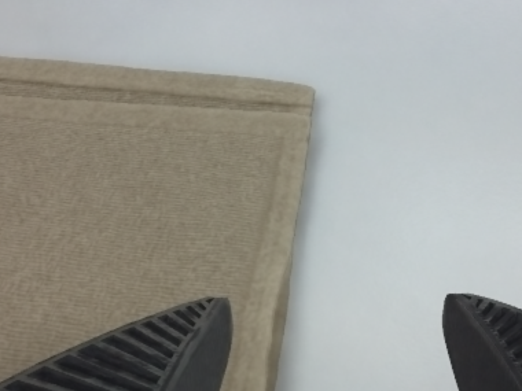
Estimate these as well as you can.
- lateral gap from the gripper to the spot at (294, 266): 15 millimetres left
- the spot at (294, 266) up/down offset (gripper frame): 59 millimetres down
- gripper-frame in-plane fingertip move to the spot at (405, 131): 37 millimetres right, 25 millimetres down
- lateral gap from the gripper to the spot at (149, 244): 73 millimetres left
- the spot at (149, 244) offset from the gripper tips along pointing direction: 129 millimetres
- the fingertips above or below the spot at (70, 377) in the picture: above
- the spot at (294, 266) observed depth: 289 millimetres
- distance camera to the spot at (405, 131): 344 millimetres
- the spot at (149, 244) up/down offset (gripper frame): 49 millimetres down
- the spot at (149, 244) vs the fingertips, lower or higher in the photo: higher
